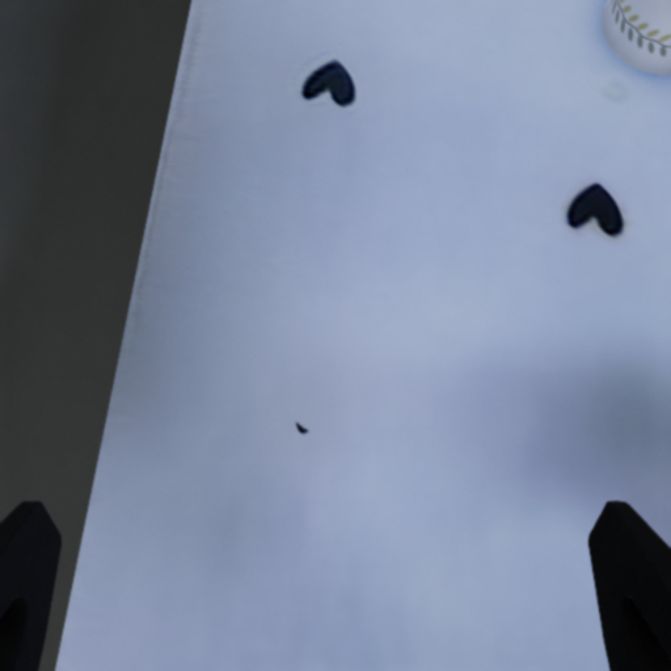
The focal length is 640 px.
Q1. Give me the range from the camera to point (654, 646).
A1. 10.4 centimetres

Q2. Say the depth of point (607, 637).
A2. 11.2 centimetres

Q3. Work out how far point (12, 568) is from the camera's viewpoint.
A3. 10.2 centimetres

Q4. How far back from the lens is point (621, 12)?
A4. 34.0 centimetres

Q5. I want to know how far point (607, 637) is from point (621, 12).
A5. 33.7 centimetres

